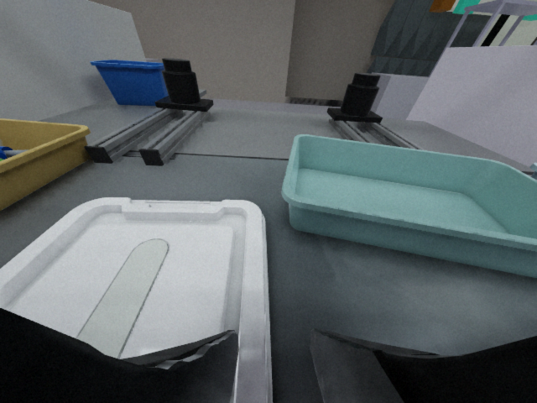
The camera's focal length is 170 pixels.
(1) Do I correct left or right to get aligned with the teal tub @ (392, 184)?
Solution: That's right.
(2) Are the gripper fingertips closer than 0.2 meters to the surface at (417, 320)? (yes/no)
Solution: yes
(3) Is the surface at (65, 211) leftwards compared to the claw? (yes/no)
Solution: yes
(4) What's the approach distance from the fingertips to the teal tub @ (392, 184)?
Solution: Around 23.3 centimeters forward.
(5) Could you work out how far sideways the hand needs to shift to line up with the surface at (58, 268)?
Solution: 18.2 centimeters left to line up with the surface at (58, 268).
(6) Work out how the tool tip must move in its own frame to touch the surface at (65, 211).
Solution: The TCP reaches the surface at (65, 211) after a tool-frame translation of 26.0 centimeters left, 2.6 centimeters up and 13.3 centimeters forward.
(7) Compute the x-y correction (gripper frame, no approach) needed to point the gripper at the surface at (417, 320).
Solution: Aligning the claw with the surface at (417, 320) in gripper coordinates takes 12.7 centimeters right and 5.2 centimeters down.
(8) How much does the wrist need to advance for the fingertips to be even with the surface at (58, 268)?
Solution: Roughly 5.7 centimeters.
